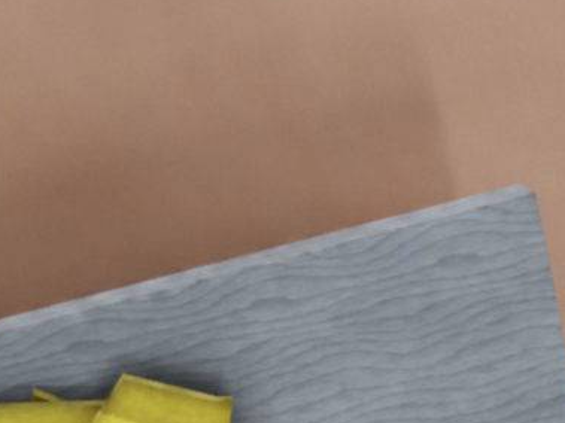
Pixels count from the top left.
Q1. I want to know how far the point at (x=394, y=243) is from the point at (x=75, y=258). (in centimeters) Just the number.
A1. 16.4

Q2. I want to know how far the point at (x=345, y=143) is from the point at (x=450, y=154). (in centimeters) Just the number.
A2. 4.7

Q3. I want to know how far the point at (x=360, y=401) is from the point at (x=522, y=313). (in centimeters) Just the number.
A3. 6.3

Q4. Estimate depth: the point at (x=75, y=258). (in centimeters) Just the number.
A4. 35.6

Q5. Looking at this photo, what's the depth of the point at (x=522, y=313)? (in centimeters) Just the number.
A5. 26.0

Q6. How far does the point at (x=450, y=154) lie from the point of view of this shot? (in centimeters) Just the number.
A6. 34.2

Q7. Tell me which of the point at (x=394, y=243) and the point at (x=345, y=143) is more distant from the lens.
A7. point at (x=345, y=143)

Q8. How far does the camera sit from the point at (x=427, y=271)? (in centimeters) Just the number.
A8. 25.8

